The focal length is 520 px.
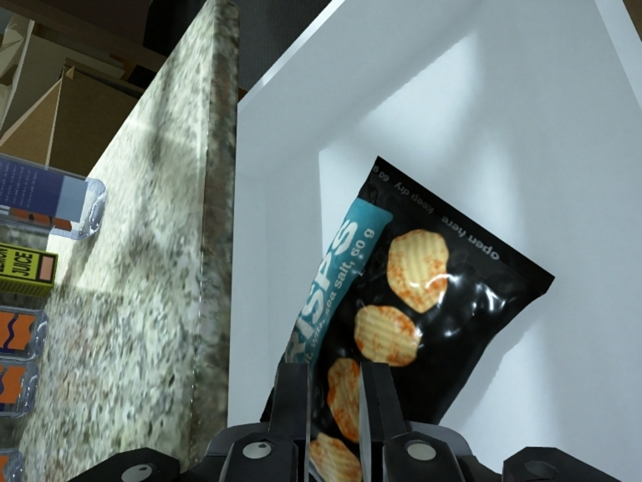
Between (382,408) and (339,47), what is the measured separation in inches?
13.42

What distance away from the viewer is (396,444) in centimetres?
8.8

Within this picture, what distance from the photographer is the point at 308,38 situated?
0.385 meters

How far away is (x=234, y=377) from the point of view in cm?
44.4

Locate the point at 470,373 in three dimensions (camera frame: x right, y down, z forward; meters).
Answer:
(0.081, 0.072, 0.281)

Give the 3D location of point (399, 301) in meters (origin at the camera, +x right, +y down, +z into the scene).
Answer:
(0.047, 0.036, 0.307)

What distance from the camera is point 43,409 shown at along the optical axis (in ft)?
1.826

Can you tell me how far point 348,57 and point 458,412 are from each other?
0.272 metres

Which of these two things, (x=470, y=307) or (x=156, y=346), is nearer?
(x=470, y=307)

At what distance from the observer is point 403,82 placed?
413 millimetres

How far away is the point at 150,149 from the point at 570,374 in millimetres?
377

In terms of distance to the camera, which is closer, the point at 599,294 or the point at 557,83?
the point at 599,294

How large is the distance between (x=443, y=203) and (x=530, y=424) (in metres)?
0.139

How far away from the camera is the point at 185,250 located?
345 millimetres

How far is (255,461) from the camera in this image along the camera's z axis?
83mm

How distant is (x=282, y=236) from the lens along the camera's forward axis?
1.652ft
